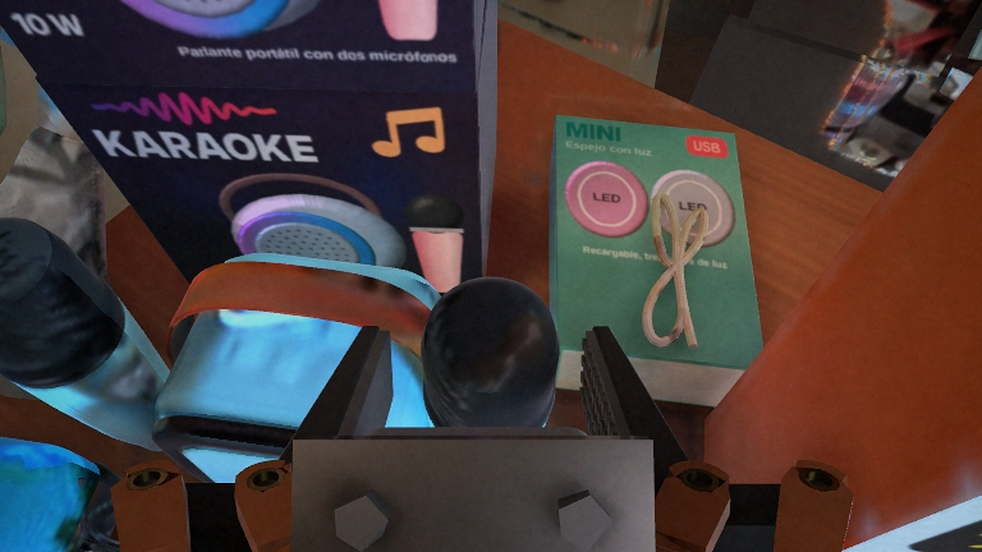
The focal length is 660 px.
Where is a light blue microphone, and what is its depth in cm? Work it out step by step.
Pixel: (481, 348)
Opposite edges: (420, 352), (559, 352)
Size in the image = 559 - 420 = 139 px
Physical size ≈ 3.5 cm
Distance from the camera = focal length · physical size / size in the image = 660 · 3.5 / 139 = 16.6 cm
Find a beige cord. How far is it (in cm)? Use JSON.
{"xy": [679, 257], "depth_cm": 27.4}
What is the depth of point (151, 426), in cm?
25.1
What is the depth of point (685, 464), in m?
0.110
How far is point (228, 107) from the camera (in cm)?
21.2
